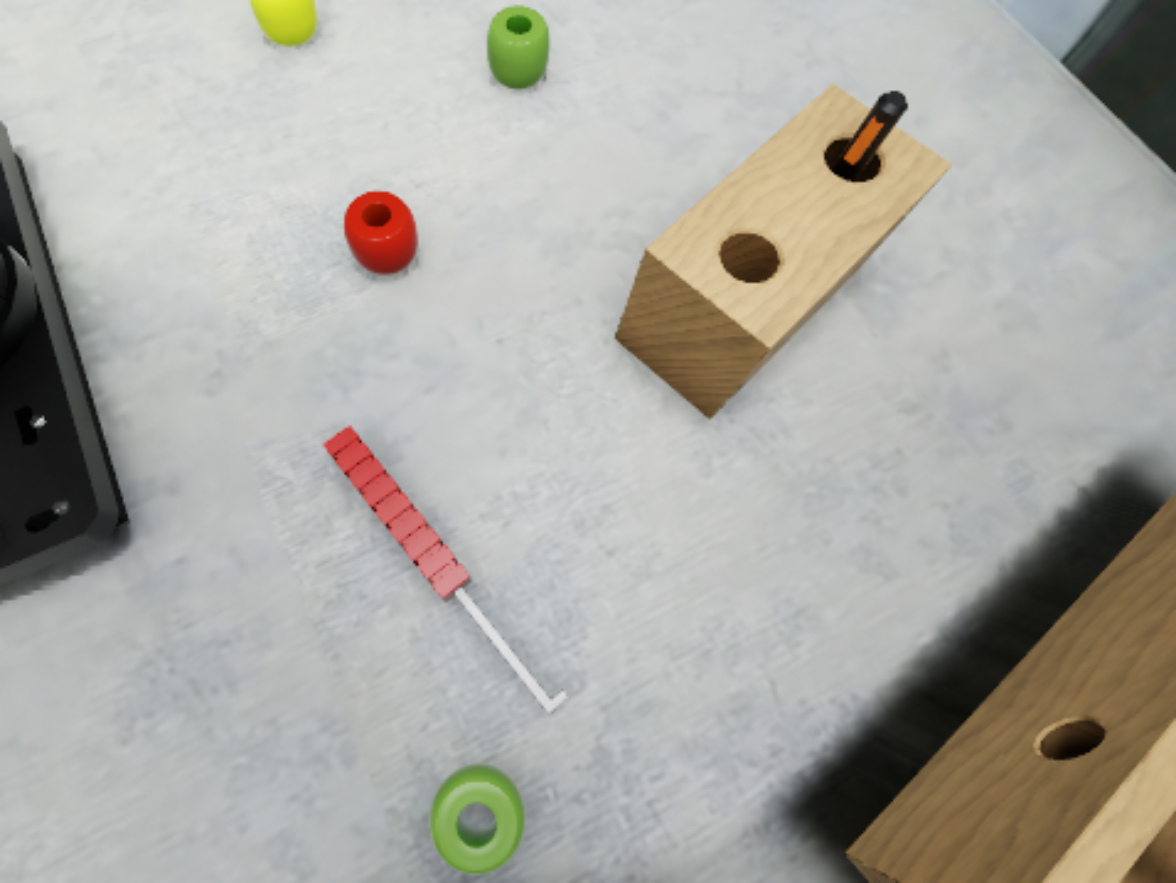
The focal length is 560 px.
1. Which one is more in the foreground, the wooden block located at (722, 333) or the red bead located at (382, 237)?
The wooden block.
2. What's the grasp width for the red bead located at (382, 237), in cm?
2.8 centimeters.
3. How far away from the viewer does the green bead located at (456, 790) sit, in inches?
6.3 inches.
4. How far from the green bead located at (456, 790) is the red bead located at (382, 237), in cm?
19.5 centimeters.
